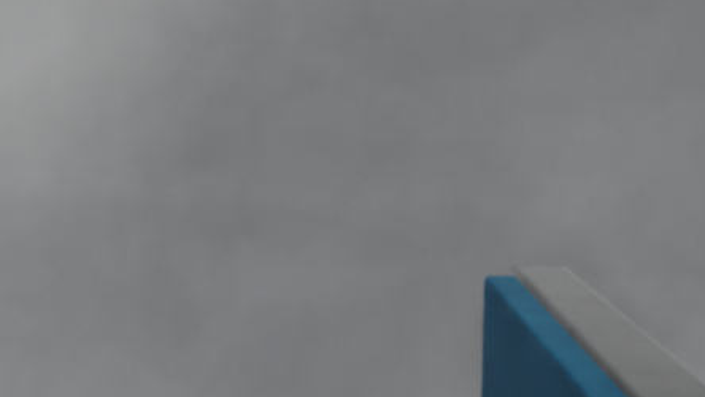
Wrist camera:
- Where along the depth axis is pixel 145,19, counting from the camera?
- 232 millimetres
